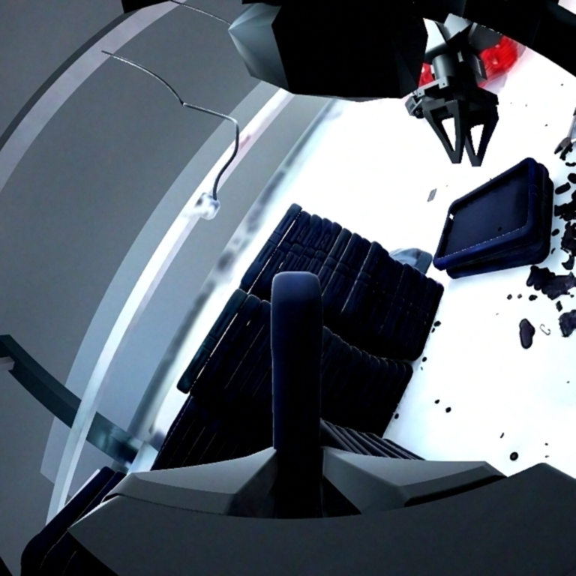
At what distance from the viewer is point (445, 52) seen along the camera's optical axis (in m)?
0.228

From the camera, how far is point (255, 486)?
44 mm

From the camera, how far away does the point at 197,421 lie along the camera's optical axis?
34.1cm

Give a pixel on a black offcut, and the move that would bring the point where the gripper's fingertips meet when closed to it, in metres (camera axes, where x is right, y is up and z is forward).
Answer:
(528, 328), offset (0.260, 0.023, 0.137)

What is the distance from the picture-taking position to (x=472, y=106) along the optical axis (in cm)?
24.4

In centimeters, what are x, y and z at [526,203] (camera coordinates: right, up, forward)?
(30.8, 10.9, 26.8)

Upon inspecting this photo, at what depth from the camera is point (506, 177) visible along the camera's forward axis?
318 mm

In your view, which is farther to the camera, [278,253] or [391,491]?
[278,253]

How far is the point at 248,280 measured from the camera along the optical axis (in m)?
0.371

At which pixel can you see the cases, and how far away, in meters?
(367,376), 0.375 meters

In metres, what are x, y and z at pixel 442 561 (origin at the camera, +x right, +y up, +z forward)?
(0.017, -0.029, 0.017)

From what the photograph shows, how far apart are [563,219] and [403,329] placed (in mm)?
288

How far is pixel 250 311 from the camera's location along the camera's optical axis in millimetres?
331

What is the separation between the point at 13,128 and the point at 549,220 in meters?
0.871

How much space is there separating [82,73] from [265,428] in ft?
2.484

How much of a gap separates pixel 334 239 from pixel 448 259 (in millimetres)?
178

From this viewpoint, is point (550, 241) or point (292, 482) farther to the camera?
point (550, 241)

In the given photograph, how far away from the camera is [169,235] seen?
393 millimetres

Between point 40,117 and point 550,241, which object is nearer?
point 550,241
